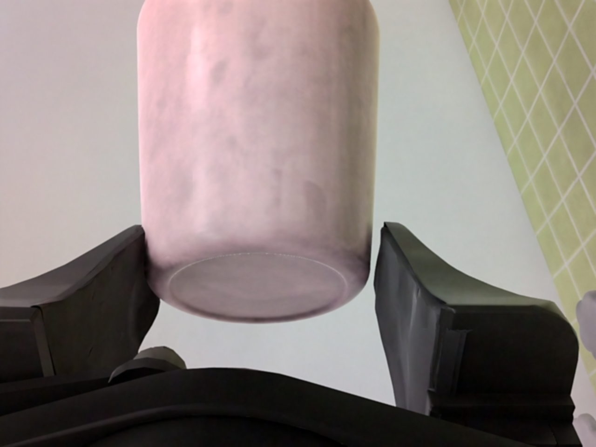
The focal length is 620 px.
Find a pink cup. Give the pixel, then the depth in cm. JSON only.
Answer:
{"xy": [250, 142], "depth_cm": 14.2}

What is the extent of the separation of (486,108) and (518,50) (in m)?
0.103

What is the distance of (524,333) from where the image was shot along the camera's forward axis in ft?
0.319

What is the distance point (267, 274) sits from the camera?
0.151 metres

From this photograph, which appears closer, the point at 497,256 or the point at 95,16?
the point at 497,256

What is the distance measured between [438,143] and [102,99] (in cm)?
38.2

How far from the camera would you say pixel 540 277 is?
2.013ft

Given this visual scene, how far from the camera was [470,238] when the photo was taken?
633 millimetres

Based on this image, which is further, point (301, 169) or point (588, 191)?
point (588, 191)

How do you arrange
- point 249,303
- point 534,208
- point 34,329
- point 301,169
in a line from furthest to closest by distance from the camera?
point 534,208 → point 249,303 → point 301,169 → point 34,329

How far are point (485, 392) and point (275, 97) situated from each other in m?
0.081

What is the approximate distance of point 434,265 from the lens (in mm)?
130

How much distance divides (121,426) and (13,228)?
634mm

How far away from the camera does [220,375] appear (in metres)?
0.077

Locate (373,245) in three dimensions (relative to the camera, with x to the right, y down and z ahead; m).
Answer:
(0.076, 0.022, 0.631)

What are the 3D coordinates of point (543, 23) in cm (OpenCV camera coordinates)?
(21.5, -17.6, 54.7)

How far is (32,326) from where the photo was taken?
9.4 cm

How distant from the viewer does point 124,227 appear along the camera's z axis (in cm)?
64.5
